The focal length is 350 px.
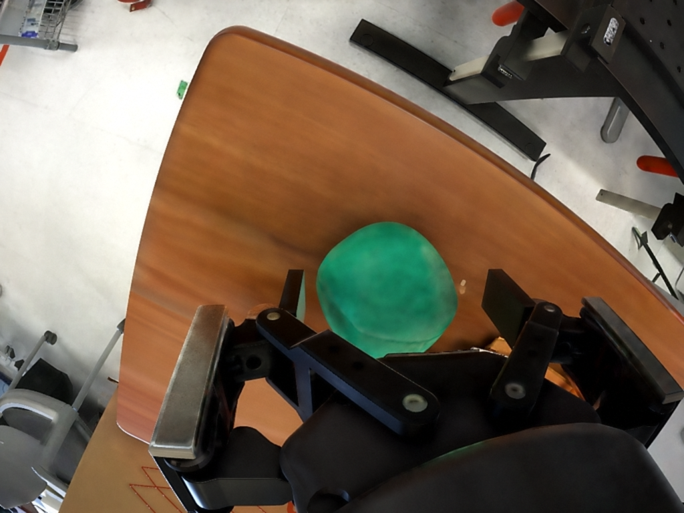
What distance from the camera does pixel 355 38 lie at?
2.436 feet

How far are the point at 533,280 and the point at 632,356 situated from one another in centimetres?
13.0

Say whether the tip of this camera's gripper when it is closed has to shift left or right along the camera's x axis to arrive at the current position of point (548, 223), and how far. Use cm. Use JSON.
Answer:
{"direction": "right", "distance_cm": 10.1}

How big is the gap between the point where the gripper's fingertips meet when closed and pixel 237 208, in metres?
0.09

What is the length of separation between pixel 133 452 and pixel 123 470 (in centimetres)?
2.3

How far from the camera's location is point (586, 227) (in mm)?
191

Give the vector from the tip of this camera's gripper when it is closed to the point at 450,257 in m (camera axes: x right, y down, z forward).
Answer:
(0.037, -0.008, 0.024)

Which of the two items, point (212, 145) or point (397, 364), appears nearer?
point (397, 364)

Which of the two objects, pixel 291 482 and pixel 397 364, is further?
pixel 397 364

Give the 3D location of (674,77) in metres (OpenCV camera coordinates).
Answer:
(0.242, -0.130, 0.146)

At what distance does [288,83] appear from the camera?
0.16m

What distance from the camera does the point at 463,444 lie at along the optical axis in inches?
2.61

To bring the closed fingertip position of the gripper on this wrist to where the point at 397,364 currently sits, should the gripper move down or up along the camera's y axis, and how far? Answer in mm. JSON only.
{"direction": "down", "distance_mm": 21}

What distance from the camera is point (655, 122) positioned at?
0.17 metres

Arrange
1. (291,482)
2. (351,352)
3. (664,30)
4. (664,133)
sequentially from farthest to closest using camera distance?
(664,133) → (664,30) → (351,352) → (291,482)

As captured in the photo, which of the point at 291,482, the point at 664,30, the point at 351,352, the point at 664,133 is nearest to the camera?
the point at 291,482

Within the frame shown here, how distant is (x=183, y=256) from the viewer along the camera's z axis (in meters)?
0.19

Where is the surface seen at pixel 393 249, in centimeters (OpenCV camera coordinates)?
(2.1, -0.3, 14.1)

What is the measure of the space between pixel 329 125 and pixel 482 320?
0.15 meters

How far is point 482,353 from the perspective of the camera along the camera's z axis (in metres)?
0.10

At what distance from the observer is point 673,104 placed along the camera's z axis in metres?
0.17

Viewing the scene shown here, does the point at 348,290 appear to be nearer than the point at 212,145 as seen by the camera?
Yes

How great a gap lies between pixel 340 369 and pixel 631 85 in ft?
0.86

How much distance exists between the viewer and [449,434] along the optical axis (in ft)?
0.23

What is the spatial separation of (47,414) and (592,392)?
3.791 ft

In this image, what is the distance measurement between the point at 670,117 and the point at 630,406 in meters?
0.25

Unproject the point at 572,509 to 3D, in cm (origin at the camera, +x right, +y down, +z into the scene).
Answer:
(2.6, 2.9, 2.6)
